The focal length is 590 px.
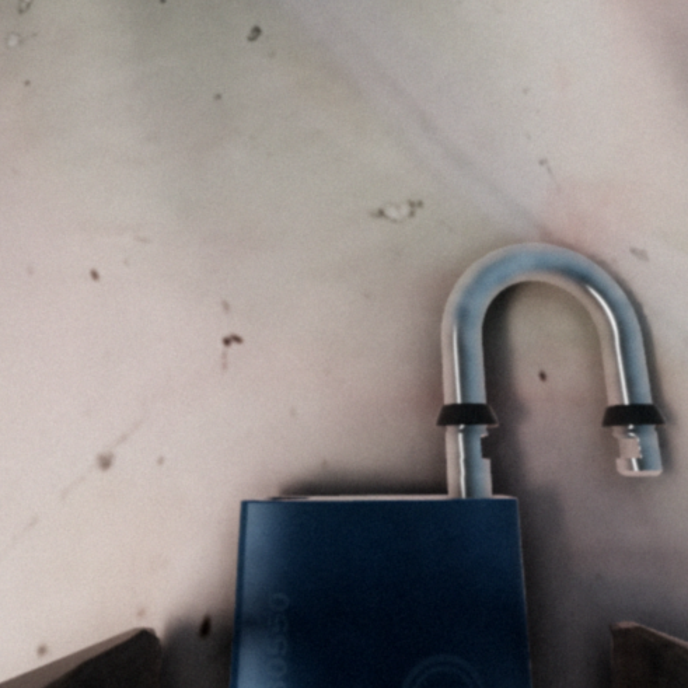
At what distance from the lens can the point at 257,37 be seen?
11.0 centimetres

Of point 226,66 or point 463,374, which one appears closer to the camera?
point 463,374

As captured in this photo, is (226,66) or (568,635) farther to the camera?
(226,66)

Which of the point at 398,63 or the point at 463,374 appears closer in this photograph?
the point at 463,374

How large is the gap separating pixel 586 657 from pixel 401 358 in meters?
0.049

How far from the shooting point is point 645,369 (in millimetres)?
88

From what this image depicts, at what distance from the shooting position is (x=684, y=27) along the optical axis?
4.08 inches

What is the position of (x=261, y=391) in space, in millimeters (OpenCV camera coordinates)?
(-13, 7, 97)

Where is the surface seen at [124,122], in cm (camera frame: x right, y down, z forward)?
(-4.1, -4.2, 10.8)

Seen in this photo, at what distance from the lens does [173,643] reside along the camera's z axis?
91 mm

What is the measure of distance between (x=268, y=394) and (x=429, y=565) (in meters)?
0.036

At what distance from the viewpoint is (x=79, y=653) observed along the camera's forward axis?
0.072 m

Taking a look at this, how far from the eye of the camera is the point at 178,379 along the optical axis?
0.098 metres

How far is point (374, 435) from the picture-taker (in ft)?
0.309

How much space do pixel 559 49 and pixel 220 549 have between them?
10.6 cm

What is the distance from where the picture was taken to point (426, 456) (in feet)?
0.305

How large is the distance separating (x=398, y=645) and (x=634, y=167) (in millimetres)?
85
